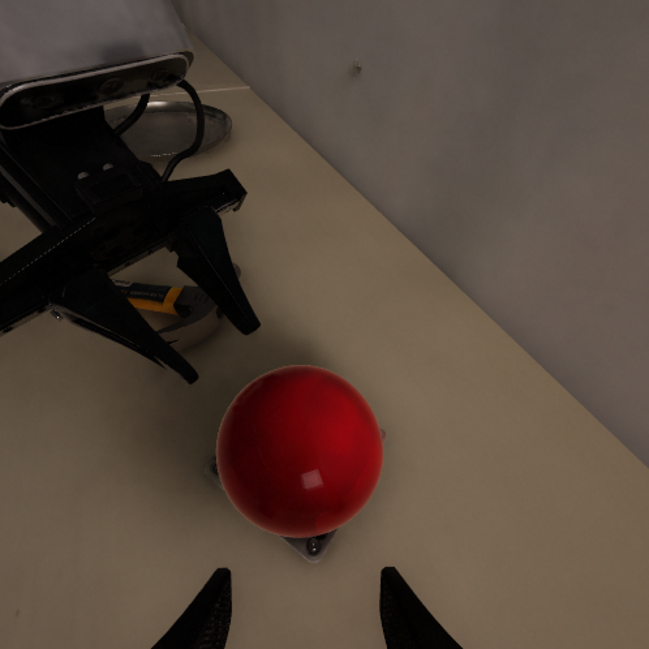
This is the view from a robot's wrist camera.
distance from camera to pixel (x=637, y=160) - 7.1 inches
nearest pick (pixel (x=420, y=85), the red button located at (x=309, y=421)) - The red button located at (x=309, y=421)
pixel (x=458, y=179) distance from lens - 11.3 inches
